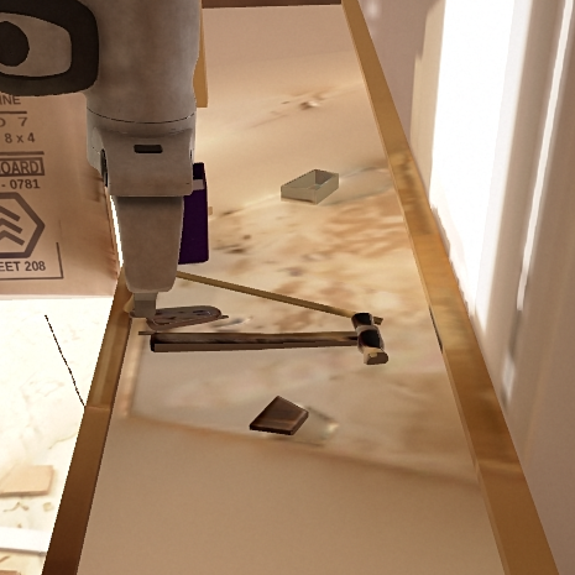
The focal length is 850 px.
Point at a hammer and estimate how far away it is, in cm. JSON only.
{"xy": [364, 329], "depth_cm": 87.1}
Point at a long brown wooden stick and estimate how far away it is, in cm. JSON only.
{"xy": [215, 282], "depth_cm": 97.2}
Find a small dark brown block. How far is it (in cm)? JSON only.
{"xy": [278, 421], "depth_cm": 77.2}
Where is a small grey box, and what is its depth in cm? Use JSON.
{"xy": [319, 187], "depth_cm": 112.4}
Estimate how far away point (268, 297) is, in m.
0.94
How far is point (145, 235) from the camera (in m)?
0.64
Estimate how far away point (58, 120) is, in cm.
101.5
